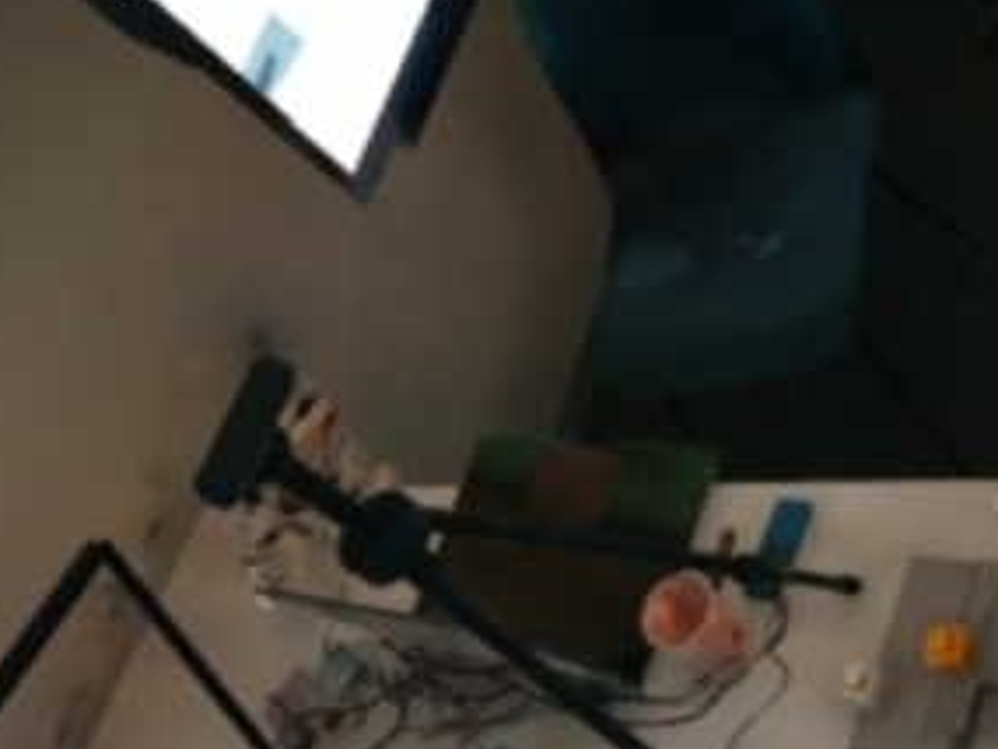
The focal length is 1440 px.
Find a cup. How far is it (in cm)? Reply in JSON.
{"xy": [684, 628], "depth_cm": 131.8}
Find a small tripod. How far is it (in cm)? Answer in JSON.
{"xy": [383, 523], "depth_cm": 92.0}
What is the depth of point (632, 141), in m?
2.17
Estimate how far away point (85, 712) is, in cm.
196.9
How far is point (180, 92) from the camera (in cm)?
209.0
